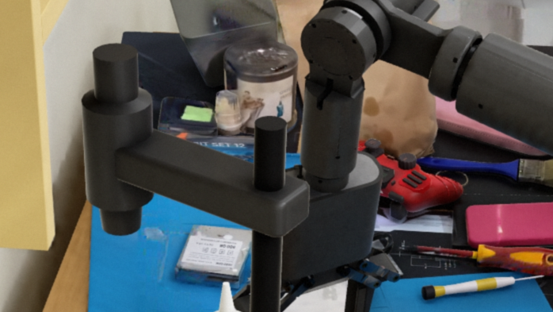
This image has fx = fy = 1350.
distance from camera to the jar at (276, 71) (m):
1.72
distance from camera to the stand at (121, 127) (m):
0.90
distance from camera to the red game controller at (406, 171) (m):
1.59
distance from camera to the spot at pixel (285, 220) (m):
0.86
distance from camera to the silver hard drive at (212, 251) (m):
1.50
distance from camera to the spot at pixel (369, 103) (m):
1.72
nearer the camera, the spot at pixel (423, 217) or the spot at pixel (74, 223):
spot at pixel (423, 217)
